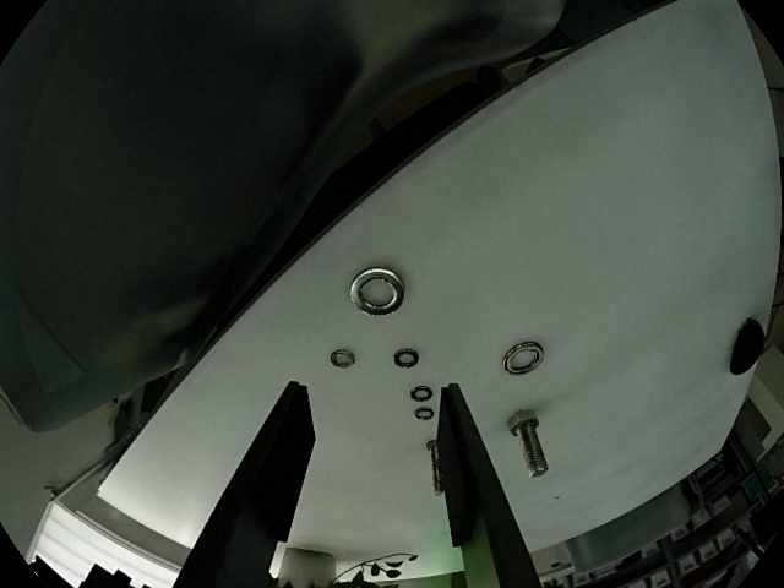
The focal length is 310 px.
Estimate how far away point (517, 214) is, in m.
0.178
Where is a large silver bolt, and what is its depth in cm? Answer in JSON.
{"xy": [533, 455], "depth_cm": 23.6}
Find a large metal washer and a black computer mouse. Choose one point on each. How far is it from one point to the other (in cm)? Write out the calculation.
Large metal washer: pixel (399, 298), depth: about 20.5 cm
Black computer mouse: pixel (736, 360), depth: about 24.1 cm
Offset across the image: about 49.7 cm
Depth offset = 24.1 - 20.5 = 3.6 cm
Distance = sqrt(offset across the image^2 + depth offset^2) = sqrt(49.7^2 + 3.6^2) = 49.8 cm
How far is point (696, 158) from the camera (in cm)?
14.3
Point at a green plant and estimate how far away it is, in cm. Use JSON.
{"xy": [308, 572], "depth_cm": 55.6}
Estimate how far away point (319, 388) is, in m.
0.257
